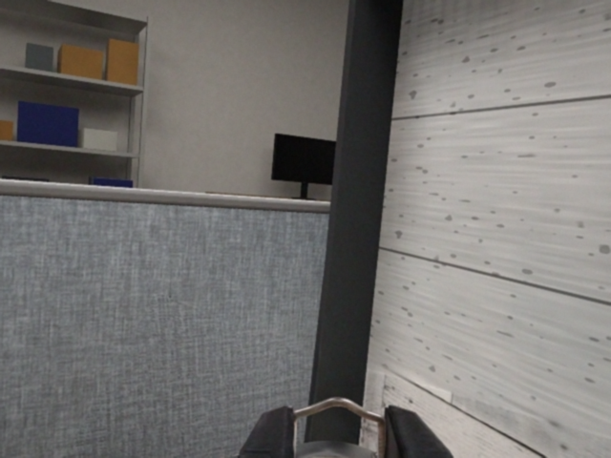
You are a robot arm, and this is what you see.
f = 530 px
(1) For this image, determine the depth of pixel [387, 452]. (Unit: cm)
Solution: Depth: 19.8 centimetres.
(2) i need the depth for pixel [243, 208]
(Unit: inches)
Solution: 17.8 inches from the camera.
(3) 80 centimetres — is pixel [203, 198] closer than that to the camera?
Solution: yep
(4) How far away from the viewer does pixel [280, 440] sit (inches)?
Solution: Maybe 6.9 inches.
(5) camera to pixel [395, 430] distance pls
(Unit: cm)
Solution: The depth is 18.4 centimetres.
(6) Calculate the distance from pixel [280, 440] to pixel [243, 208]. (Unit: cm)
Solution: Close to 29.4 centimetres.
